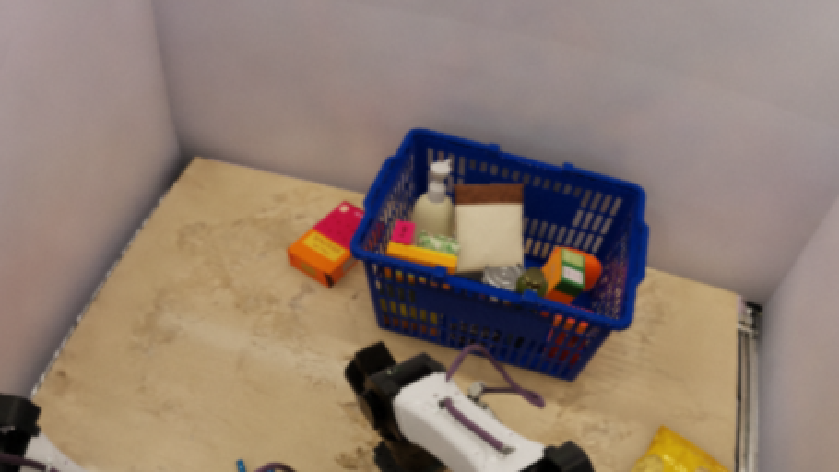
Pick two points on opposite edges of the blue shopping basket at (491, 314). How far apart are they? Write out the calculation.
True size: about 39.5 cm
Edges: (363, 214), (635, 291)
Size in pixels = sqrt((635 - 363)^2 + (291 - 214)^2) = 283 px
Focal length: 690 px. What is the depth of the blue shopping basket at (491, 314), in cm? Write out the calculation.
Depth = focal length * true size / size in pixels = 690 * 39.5 / 283 = 96.3 cm
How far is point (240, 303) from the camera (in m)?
1.092
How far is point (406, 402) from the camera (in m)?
0.633
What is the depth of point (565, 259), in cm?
104.7
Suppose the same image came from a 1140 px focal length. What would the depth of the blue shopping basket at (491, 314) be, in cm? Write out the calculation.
Depth = focal length * true size / size in pixels = 1140 * 39.5 / 283 = 159.1 cm
